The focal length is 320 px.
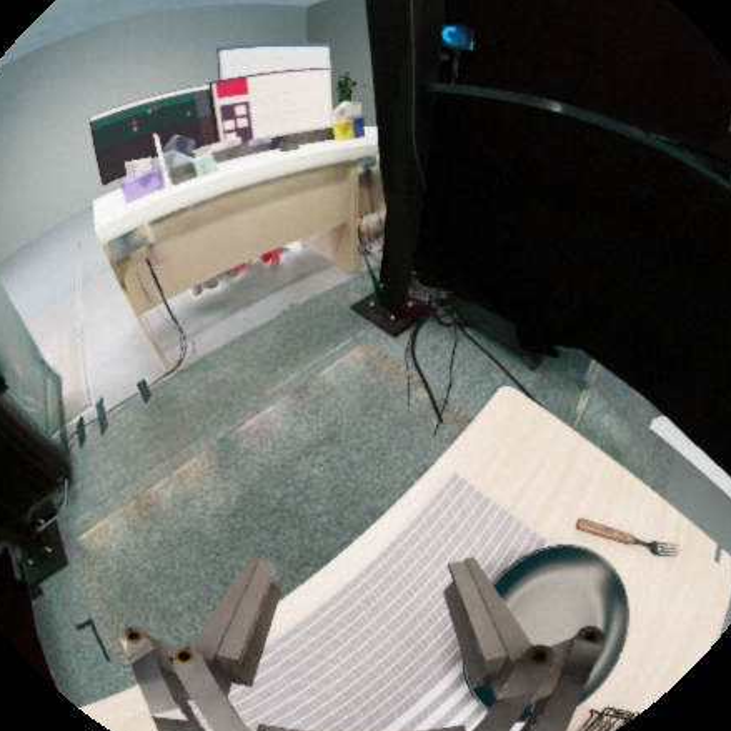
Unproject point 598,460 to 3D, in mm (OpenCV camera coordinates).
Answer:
(334, 142, 360)

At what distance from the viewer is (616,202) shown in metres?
0.741

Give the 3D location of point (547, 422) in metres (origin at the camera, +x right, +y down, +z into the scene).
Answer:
(0.263, 0.086, 0.407)

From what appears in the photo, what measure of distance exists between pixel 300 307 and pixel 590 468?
1.476 meters

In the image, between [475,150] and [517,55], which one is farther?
[475,150]

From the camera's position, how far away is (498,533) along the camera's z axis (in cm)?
30.8

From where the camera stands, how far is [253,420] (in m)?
1.158

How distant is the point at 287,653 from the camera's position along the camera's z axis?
0.219m

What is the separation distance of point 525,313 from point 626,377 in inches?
26.36

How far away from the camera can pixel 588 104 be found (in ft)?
1.902

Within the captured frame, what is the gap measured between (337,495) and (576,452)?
78.6cm

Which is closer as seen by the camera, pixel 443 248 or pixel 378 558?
pixel 378 558

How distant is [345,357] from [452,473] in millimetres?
1050

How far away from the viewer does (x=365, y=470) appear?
1.046 m

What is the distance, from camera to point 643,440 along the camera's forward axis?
1064 millimetres

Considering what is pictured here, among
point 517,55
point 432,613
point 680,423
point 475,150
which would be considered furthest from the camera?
point 680,423

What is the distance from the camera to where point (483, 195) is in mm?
1105

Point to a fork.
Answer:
[596, 530]
